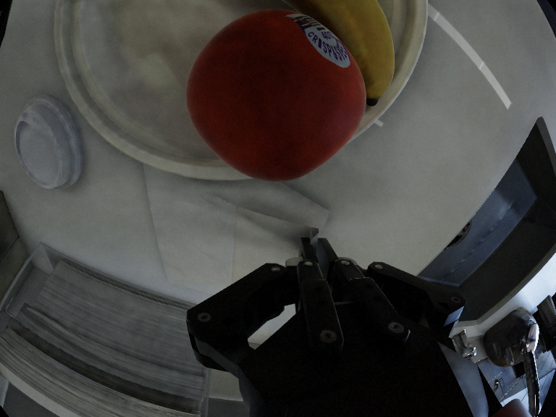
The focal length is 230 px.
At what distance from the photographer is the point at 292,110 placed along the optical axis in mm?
68

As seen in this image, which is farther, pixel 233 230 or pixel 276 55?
pixel 233 230

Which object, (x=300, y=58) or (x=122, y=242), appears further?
(x=122, y=242)

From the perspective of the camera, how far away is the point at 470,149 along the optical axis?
0.496 feet

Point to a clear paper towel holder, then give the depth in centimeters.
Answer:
[80, 319], 17.5 centimeters

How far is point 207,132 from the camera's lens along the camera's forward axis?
82 millimetres

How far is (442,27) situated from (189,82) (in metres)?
0.164

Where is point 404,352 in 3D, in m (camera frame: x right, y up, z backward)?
(0.044, -0.050, -0.063)

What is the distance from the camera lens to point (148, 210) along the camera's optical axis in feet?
0.589

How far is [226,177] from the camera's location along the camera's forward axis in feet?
0.456

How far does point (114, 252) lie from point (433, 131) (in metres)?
0.323

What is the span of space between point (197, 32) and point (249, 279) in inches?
5.46

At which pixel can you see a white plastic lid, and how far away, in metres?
(42, 118), 0.102 metres

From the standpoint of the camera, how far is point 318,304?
83 millimetres

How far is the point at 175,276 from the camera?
0.230 m

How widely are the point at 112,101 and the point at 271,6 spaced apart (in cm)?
11.1

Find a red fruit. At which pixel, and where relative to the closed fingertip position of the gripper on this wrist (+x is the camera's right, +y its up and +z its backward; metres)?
(279, 100), offset (-0.024, 0.064, 0.103)

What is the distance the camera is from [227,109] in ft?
0.232

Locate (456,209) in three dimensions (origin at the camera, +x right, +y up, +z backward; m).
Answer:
(0.181, -0.001, -0.191)

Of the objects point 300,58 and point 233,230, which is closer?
point 300,58
